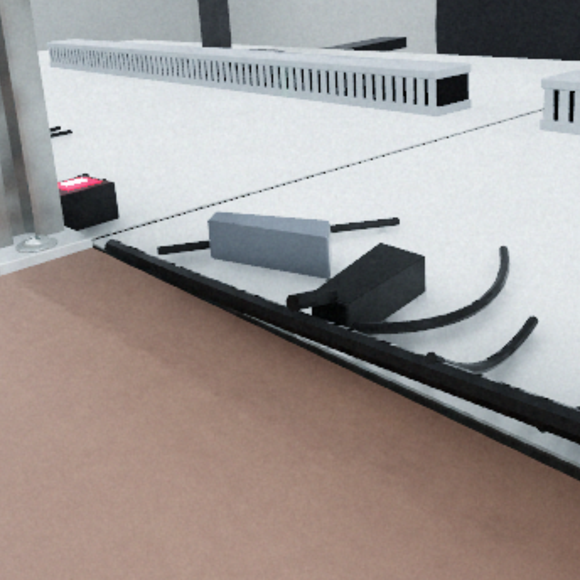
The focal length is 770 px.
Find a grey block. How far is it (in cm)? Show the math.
Location: (299, 240)
Endpoints: (267, 267), (272, 216)
Span in pixels = √((272 − 267)² + (267 − 216)²) = 51 px
Real span ≈ 2.4 cm
Depth = focal length × real span ÷ span in pixels = 770 × 2.4 ÷ 51 = 36.2 cm
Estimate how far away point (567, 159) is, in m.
0.501
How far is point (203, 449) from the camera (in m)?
0.200
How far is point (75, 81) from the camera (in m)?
1.048
